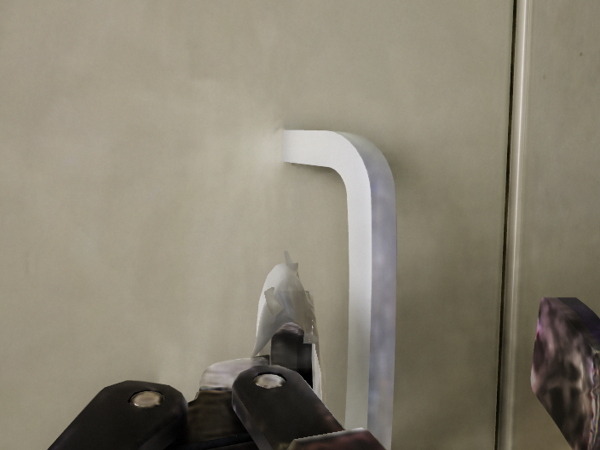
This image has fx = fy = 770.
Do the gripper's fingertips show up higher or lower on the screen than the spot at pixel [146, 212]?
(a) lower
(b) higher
(a)

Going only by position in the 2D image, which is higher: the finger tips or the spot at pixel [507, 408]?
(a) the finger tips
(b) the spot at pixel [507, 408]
(a)

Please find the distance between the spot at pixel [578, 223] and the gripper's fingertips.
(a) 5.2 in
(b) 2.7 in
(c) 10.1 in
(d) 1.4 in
(a)

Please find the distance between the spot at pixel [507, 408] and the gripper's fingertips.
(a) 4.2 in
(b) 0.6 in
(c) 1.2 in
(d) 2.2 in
(a)

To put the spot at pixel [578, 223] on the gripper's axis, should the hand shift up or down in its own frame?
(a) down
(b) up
(a)

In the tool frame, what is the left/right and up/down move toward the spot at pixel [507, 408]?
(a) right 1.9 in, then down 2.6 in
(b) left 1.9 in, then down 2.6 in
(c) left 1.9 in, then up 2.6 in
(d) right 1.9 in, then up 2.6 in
(a)

